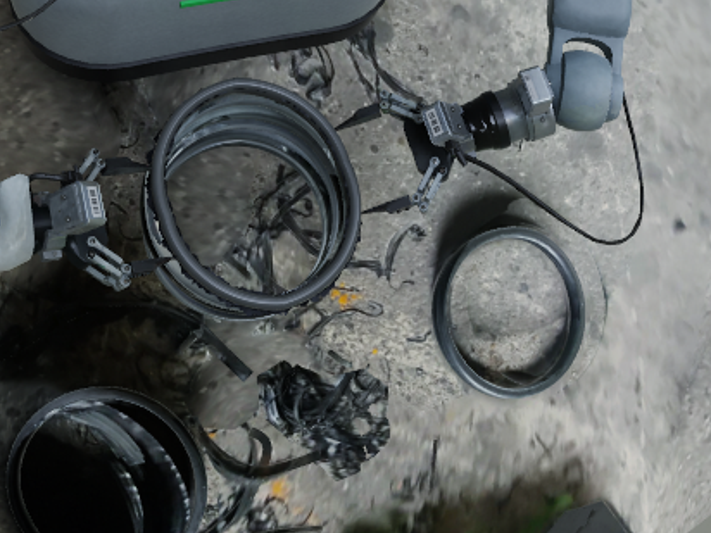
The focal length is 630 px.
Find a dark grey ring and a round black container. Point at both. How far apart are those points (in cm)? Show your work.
Dark grey ring: pixel (318, 290), depth ≈ 67.8 cm
Round black container: pixel (68, 397), depth ≈ 74.6 cm
Gap across the image ≈ 34.2 cm
Depth gap = 74.6 − 67.8 = 6.8 cm
Straight-line distance = √(gap across the image² + depth gap²) = √(34.2² + 6.8²) = 34.9 cm
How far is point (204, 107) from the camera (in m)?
0.743
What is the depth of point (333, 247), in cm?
77.3
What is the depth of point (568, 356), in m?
0.880
